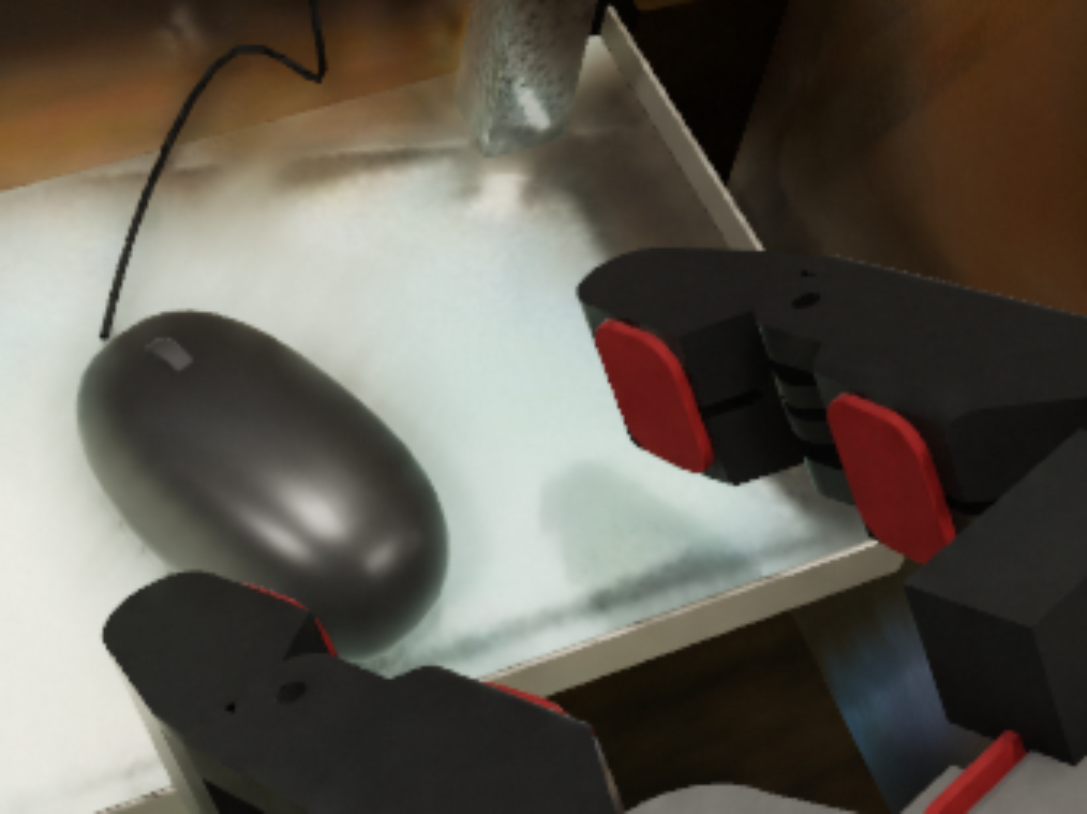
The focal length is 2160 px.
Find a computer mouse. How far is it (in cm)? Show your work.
Location: (191, 416)
Opposite edges: (93, 355), (433, 610)
Apparent size = sqrt((433 - 93)^2 + (610 - 355)^2) = 425 px
Real size: about 10.4 cm
Distance from the camera = focal length * real size / apparent size = 2160 * 10.4 / 425 = 52.9 cm
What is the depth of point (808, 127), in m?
0.708
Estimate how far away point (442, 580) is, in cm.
50.5
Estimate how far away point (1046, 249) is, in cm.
58.4
